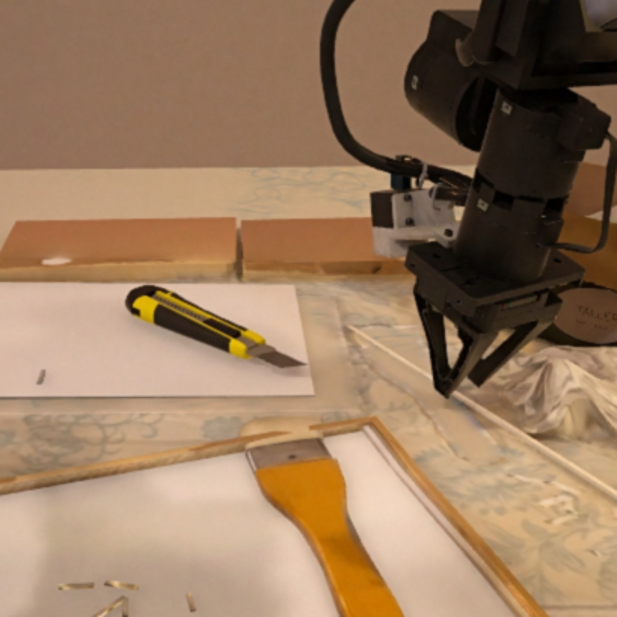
<question>Please compute the straight-line distance between the reddish-brown slab at 150,239 and the flat brush at 367,614. Report lengths in metres. Round it. Tell me briefly.</question>
<answer>Straight line: 0.53 metres.</answer>
<question>What depth would a depth sensor at the camera report for the flat brush at 367,614 (metres)? Round it. Tell me briefly.</question>
<answer>The flat brush at 367,614 sits about 0.42 metres away.</answer>
<question>depth of the crumpled white tissue at 552,395
Report lengths in metres. Round it. Tell me briefly.</question>
<answer>0.59 metres, roughly.</answer>
<question>What depth would a depth sensor at the camera report for the spot at 39,537 (metres)? Round it. Tell me briefly.</question>
<answer>Its depth is about 0.47 metres.</answer>
<question>So how far away from us is the spot at 44,249 in this picture (metres)? Round it. Tell me briefly.</question>
<answer>It's roughly 0.83 metres from the lens.</answer>
